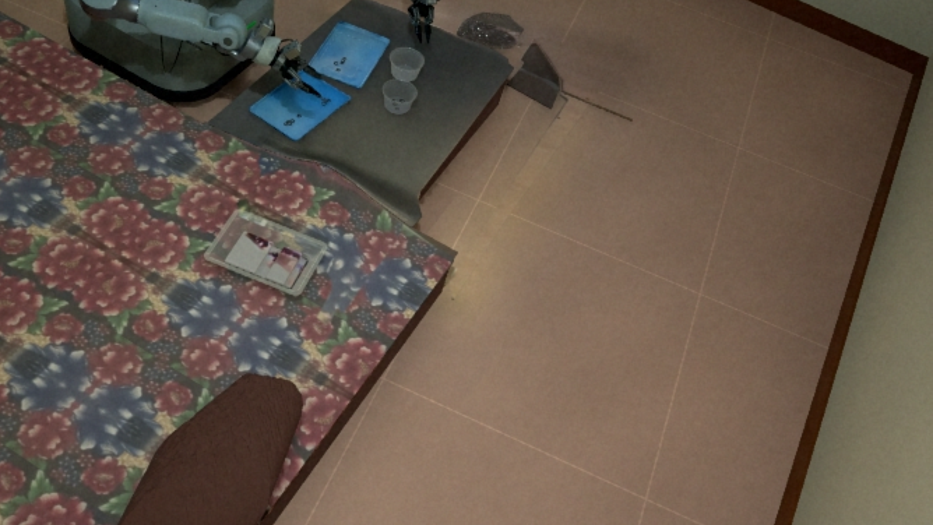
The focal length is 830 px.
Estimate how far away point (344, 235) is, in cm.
243.5
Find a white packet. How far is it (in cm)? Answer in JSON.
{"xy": [242, 252], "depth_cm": 232.1}
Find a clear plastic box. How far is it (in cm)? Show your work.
Location: (239, 217)
Endpoints: (219, 232), (313, 270)
Size in the image = sqrt((313 - 219)^2 + (270 - 232)^2) = 101 px
Real size: about 28.8 cm
Depth = focal length * real size / size in the image = 830 * 28.8 / 101 = 236.7 cm
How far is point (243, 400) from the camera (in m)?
1.971
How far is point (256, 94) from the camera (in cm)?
272.6
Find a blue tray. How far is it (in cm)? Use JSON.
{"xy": [361, 53], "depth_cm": 291.8}
